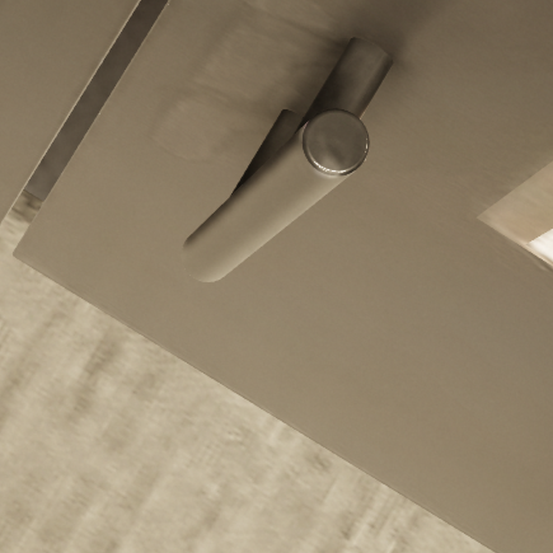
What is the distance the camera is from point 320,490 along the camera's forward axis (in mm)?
1103

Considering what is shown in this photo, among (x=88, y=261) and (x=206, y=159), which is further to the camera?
(x=88, y=261)

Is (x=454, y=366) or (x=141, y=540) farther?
(x=141, y=540)

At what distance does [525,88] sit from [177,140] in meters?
0.196

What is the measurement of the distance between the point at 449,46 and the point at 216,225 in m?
0.097

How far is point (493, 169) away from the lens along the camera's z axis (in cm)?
57.9

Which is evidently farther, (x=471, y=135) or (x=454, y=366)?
(x=454, y=366)

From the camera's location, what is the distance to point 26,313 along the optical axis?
1.092 m

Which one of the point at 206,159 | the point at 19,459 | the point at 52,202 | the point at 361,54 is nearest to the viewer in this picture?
the point at 361,54

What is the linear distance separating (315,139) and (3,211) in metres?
0.435

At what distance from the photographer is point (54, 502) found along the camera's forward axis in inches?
42.75

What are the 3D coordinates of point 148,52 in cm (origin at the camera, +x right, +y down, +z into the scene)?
(-2.8, -4.8, 64.4)

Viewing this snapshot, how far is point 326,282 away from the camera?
0.760m

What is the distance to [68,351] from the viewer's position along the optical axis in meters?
1.093

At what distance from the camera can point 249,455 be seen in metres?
1.100

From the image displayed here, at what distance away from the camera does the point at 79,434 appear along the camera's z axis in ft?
3.577

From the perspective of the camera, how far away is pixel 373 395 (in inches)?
34.17

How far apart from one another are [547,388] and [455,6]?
0.244 m

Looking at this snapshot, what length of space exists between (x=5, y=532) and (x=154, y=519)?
0.055 metres

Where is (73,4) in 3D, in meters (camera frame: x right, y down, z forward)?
(-0.044, -0.059, 0.642)

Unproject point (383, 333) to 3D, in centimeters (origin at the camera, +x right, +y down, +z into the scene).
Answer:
(2.8, 1.5, 77.9)

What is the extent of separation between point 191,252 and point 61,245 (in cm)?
28.6

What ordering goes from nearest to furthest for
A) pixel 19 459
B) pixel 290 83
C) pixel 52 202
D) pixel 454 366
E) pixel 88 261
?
pixel 290 83 < pixel 454 366 < pixel 52 202 < pixel 88 261 < pixel 19 459
